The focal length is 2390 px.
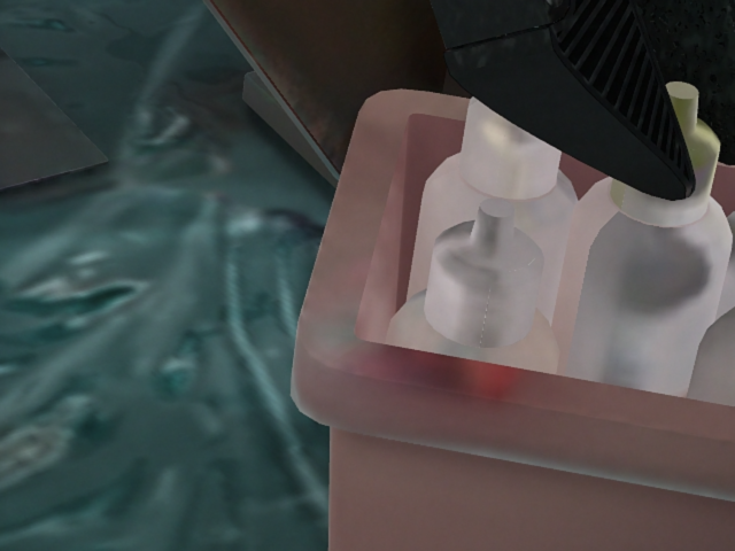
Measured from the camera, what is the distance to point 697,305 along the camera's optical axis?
48.4 cm

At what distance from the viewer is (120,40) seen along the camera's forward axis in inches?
28.08

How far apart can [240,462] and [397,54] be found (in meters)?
0.13

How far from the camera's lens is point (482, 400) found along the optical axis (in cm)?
45.1

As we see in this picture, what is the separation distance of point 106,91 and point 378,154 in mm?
190

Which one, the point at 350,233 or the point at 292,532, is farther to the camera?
the point at 292,532

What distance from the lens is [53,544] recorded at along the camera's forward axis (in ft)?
1.73

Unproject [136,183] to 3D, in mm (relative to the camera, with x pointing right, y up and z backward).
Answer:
(-63, 25, -651)

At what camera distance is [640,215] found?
47.7 centimetres

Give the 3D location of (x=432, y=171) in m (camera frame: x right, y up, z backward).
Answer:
(0.015, 0.023, -0.540)

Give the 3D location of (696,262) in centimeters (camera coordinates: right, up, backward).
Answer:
(6.6, 0.3, -47.7)

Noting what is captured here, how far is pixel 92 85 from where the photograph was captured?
69.0 cm

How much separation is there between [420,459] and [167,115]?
9.24 inches

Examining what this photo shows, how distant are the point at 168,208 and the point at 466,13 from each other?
0.693 feet

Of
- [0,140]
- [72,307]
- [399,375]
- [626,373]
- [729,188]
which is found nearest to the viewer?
[399,375]

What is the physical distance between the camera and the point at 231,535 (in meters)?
0.54

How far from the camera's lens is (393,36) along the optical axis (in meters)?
0.62

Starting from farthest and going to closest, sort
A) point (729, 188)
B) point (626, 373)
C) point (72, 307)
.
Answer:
point (72, 307) > point (729, 188) > point (626, 373)

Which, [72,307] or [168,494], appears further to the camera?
[72,307]

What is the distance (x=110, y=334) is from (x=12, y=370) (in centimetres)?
2.9

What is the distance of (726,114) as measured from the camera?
1.573 ft

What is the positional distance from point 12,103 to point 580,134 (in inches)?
10.20
